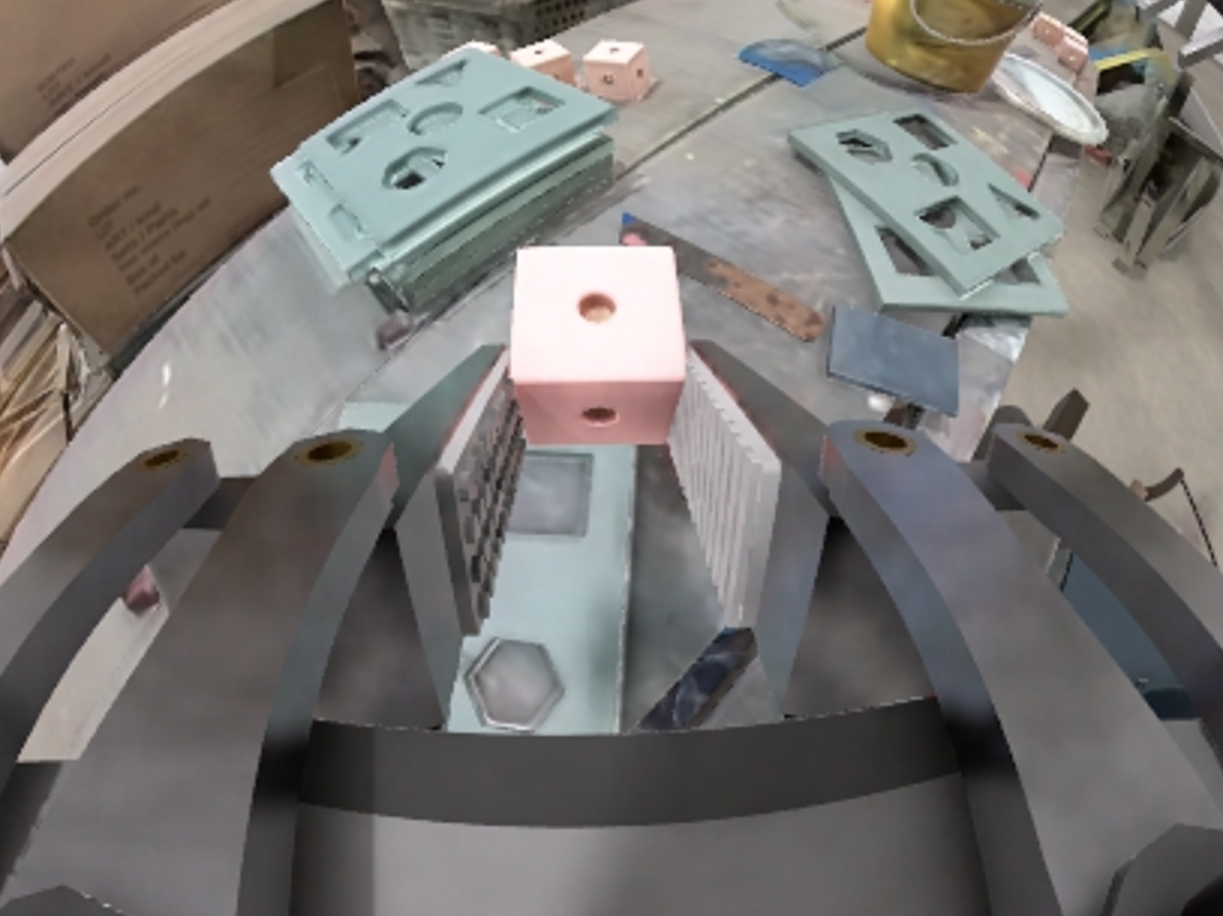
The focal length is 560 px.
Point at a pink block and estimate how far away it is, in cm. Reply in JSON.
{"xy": [620, 310], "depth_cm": 9.3}
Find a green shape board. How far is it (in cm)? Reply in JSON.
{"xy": [984, 184], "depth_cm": 22.9}
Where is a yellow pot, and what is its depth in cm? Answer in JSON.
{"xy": [945, 37], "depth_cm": 24.3}
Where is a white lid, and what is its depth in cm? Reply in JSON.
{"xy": [1077, 109], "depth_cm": 28.6}
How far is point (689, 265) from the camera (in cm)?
23.3
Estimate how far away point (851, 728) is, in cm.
2.3
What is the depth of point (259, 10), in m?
0.542
